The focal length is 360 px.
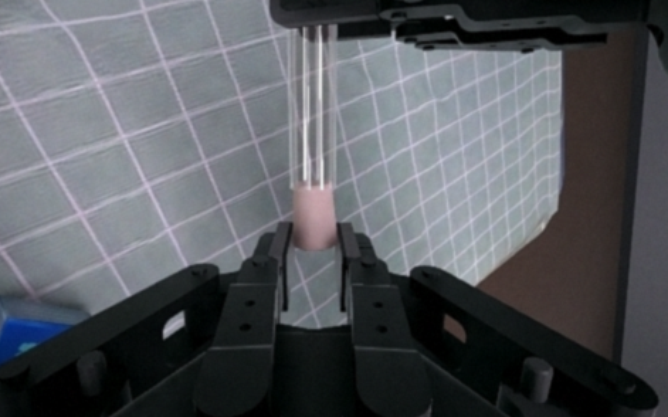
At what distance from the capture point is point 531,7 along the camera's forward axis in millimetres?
96

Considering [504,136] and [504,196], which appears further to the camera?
[504,196]

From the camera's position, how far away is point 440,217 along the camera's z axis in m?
0.494

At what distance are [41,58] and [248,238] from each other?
0.196 m

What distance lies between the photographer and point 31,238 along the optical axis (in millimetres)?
223

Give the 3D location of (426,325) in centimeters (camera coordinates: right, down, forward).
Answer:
(2.7, 3.5, 11.1)

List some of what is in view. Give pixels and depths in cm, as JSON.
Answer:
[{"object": "long clear cylinder", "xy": [315, 94], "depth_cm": 13.1}, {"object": "pale pink cap", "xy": [308, 213], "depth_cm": 14.2}]

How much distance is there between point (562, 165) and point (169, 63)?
71.9 cm

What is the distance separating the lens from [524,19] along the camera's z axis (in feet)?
0.320

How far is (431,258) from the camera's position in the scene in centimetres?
50.1

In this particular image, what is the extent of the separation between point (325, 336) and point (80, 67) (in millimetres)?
244

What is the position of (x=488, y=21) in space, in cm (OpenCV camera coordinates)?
(4.3, -5.2, 10.0)

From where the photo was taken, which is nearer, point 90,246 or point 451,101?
point 90,246

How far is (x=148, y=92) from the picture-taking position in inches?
9.69

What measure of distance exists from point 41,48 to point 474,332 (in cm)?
27.5

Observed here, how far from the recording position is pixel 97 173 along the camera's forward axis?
0.777 feet

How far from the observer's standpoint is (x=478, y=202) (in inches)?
21.43

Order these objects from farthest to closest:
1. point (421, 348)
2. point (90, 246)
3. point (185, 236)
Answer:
point (185, 236) > point (90, 246) > point (421, 348)
